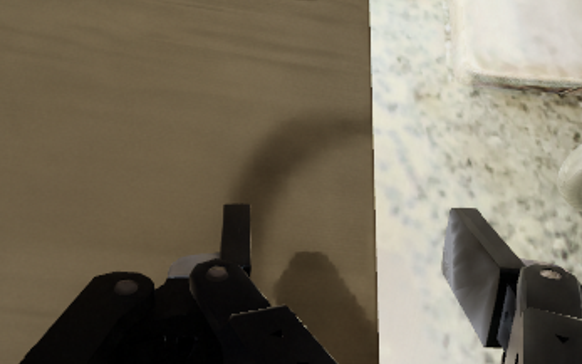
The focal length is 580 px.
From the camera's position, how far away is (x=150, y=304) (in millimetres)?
114

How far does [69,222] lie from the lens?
18.8 cm

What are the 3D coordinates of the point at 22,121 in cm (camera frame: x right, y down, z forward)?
(-9.3, -2.1, 19.6)

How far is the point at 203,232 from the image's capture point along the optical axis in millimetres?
199

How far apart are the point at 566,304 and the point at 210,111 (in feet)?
0.455

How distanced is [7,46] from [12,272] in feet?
0.275

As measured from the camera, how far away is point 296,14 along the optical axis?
24.3cm

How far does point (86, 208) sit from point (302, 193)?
7.6 cm

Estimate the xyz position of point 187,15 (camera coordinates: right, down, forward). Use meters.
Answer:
(-0.042, -0.066, 0.229)

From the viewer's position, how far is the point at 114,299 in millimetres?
111

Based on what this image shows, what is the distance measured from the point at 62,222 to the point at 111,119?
4.1cm

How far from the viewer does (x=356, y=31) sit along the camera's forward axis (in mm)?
248

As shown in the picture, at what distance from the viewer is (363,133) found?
0.230 metres

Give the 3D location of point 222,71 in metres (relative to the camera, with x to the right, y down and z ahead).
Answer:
(-0.027, -0.043, 0.224)

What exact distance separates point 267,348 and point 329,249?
0.117 metres

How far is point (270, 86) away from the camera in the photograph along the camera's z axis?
22.7 cm

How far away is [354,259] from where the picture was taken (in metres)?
0.210
